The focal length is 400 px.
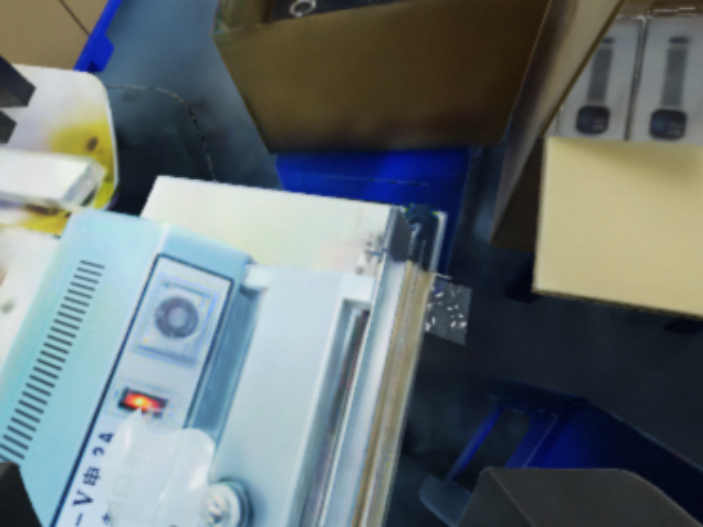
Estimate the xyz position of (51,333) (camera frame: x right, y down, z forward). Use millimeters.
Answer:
(-232, 54, 261)

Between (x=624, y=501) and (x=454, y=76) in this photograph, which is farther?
(x=454, y=76)

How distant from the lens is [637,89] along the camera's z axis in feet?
2.060

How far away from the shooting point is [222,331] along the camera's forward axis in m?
0.296

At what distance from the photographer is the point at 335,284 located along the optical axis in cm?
27.4

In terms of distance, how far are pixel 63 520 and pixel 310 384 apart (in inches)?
7.16

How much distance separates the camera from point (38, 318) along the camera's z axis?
26.6cm

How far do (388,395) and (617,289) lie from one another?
168 millimetres

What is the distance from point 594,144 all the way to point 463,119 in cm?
19.3

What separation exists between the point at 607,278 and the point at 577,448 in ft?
1.090

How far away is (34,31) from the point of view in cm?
115.7

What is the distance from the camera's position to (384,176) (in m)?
0.631

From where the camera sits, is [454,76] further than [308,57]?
Yes

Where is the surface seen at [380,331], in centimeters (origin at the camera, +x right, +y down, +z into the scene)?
(1.1, 4.5, 27.3)

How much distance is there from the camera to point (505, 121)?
57.4 centimetres

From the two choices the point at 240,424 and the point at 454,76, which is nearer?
the point at 240,424

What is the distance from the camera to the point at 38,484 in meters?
0.225
